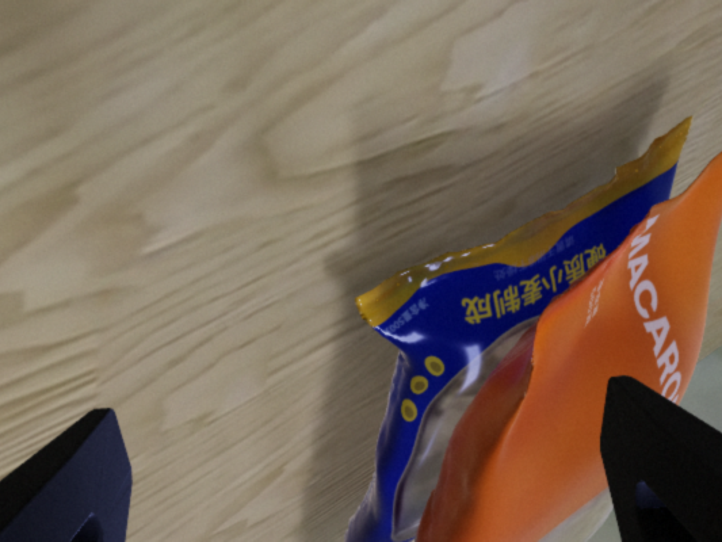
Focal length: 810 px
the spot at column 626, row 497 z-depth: 10.9 centimetres
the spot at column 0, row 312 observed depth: 21.7 centimetres
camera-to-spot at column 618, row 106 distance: 35.4 centimetres
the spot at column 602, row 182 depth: 39.0 centimetres
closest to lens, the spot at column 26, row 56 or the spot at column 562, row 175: the spot at column 26, row 56
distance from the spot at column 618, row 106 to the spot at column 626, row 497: 27.6 centimetres
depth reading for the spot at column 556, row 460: 30.4 centimetres
